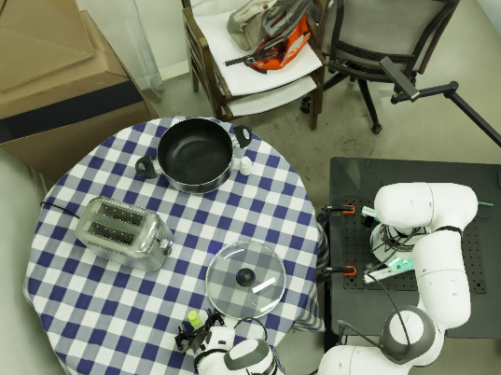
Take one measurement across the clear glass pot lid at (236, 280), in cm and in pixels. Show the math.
True size ≈ 25.0 cm
Edges: (205, 280), (286, 280)
Size in the image = 286 - 205 = 81 px
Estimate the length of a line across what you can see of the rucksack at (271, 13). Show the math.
True size ≈ 21.0 cm
Edges: (250, 0), (293, 28)
Size in the image = √((293 - 250)² + (28 - 0)²) = 51 px
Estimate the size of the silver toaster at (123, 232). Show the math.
True size ≈ 27.6 cm
Edges: (79, 218), (172, 249)
Size in the image = √((172 - 79)² + (249 - 218)²) = 98 px
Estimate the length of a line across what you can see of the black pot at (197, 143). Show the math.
True size ≈ 25.7 cm
Edges: (186, 192), (199, 117)
Size in the image = √((199 - 186)² + (192 - 117)²) = 76 px
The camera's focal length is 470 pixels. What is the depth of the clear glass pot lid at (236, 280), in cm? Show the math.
Depth = focal length · true size / size in the image = 470 · 25.0 / 81 = 145.1 cm
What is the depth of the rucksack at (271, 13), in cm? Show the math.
Depth = focal length · true size / size in the image = 470 · 21.0 / 51 = 193.5 cm
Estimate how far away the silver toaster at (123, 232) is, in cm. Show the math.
Depth = focal length · true size / size in the image = 470 · 27.6 / 98 = 132.4 cm
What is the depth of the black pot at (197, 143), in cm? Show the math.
Depth = focal length · true size / size in the image = 470 · 25.7 / 76 = 158.9 cm
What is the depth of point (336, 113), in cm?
259.2
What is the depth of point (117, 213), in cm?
136.2
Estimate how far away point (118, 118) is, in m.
1.878
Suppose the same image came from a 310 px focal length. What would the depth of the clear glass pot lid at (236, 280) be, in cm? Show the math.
Depth = focal length · true size / size in the image = 310 · 25.0 / 81 = 95.7 cm
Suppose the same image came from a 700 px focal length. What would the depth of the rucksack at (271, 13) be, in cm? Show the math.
Depth = focal length · true size / size in the image = 700 · 21.0 / 51 = 288.2 cm
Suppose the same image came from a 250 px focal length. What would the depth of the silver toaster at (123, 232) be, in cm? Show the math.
Depth = focal length · true size / size in the image = 250 · 27.6 / 98 = 70.4 cm
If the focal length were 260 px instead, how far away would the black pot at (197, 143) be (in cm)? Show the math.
Depth = focal length · true size / size in the image = 260 · 25.7 / 76 = 87.9 cm
